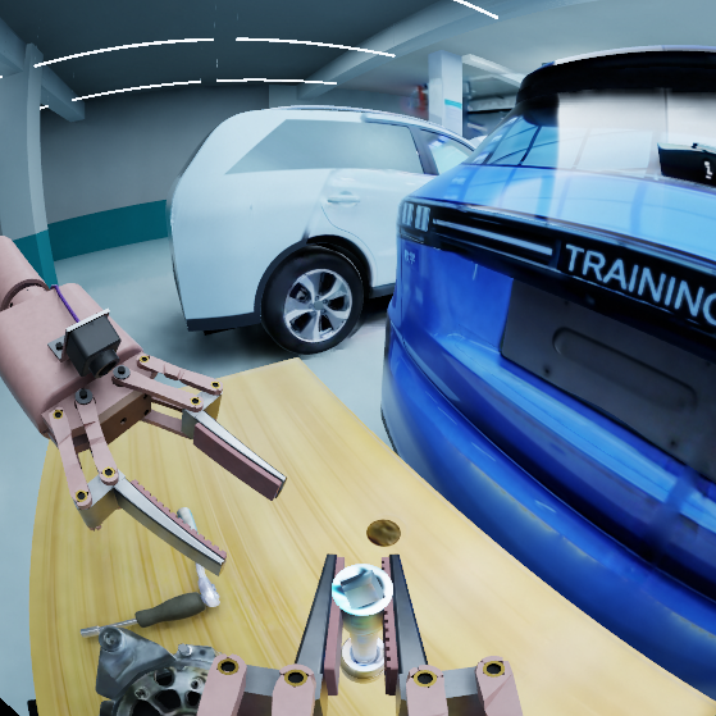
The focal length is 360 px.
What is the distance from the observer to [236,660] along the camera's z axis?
0.07m

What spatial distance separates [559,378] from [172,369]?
502mm

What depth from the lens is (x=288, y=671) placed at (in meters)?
0.07

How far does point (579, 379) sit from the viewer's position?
45.0 centimetres

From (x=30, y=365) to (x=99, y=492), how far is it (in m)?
0.08

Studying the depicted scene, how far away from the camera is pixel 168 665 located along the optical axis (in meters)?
0.17

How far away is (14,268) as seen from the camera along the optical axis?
0.17m

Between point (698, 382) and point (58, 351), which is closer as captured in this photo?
point (58, 351)

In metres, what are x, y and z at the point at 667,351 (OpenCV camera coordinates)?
(0.365, 0.003, 0.317)

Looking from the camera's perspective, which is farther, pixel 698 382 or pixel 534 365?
pixel 534 365

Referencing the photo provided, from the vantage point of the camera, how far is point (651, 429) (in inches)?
13.93

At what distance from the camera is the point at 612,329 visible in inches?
15.13

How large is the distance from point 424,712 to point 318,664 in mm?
34

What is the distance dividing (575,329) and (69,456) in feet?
1.78

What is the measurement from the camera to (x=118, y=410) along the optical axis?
16.3 cm

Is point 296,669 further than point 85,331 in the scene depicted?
No

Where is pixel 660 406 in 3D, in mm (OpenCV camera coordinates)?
(374, 72, 338)
